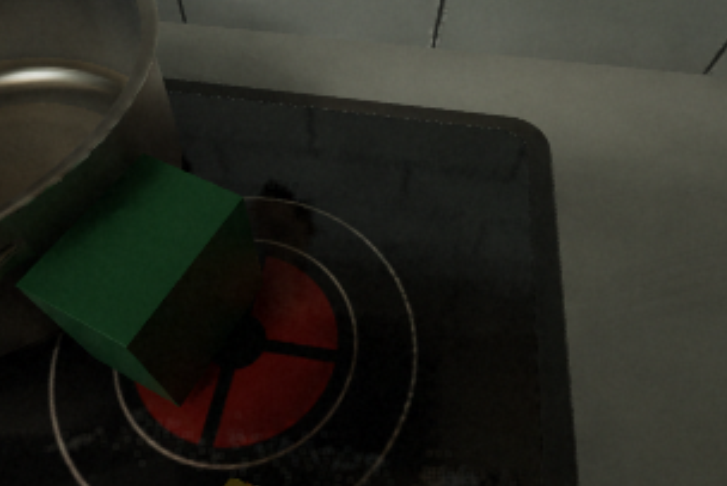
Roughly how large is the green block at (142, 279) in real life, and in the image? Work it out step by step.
Real size ≈ 4.8 cm
Opposite edges: (91, 356), (209, 182)
Size in pixels = √((209 − 91)² + (356 − 182)²) = 210 px
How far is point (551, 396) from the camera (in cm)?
12.4
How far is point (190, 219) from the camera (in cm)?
10.5
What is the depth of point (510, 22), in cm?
18.6
